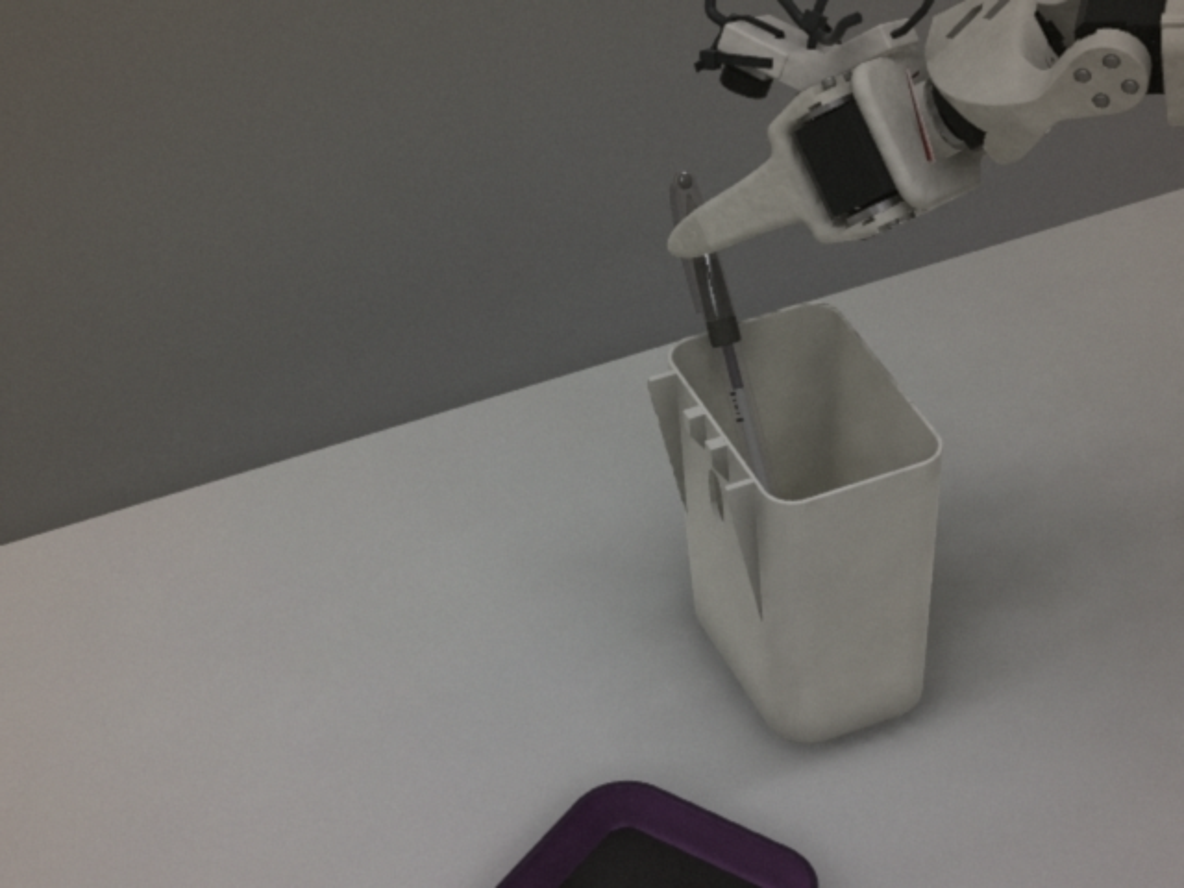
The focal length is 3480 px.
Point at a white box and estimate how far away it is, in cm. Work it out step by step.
Position in the image: (853, 518)
Endpoints: (773, 312), (862, 728)
Size in pixels = sqrt((862 - 773)^2 + (728 - 312)^2) = 425 px
True size: about 13.8 cm
Depth = focal length * true size / size in pixels = 3480 * 13.8 / 425 = 113.0 cm
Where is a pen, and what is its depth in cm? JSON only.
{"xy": [748, 413], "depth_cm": 111.1}
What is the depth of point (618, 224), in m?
1.867
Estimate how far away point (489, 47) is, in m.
1.765
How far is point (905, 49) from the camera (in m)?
1.067
